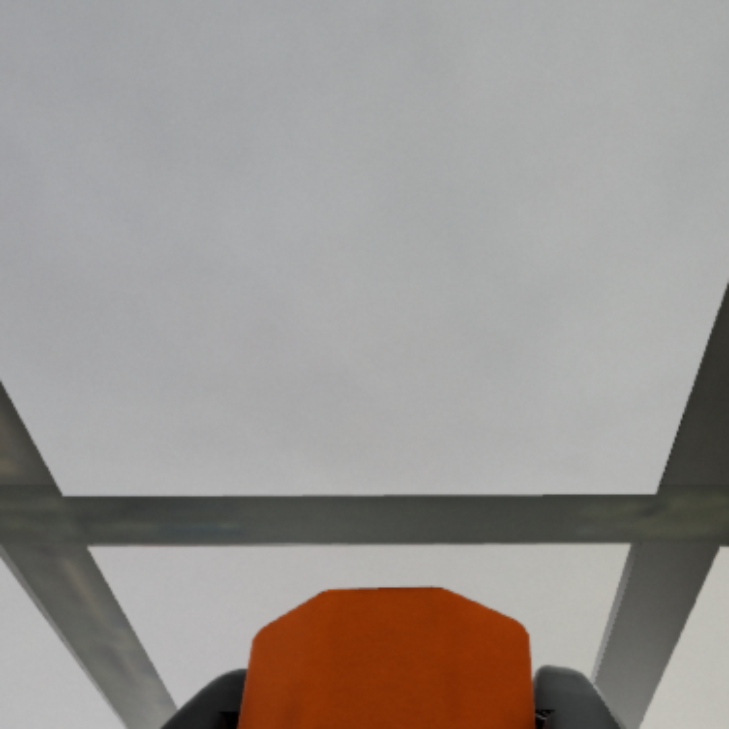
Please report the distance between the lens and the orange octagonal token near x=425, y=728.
7.7 cm
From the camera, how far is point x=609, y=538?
13.4 cm
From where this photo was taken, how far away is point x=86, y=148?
8.6 cm
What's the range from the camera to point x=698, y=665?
16.7 cm
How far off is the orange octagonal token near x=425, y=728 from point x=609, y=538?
6.6 cm
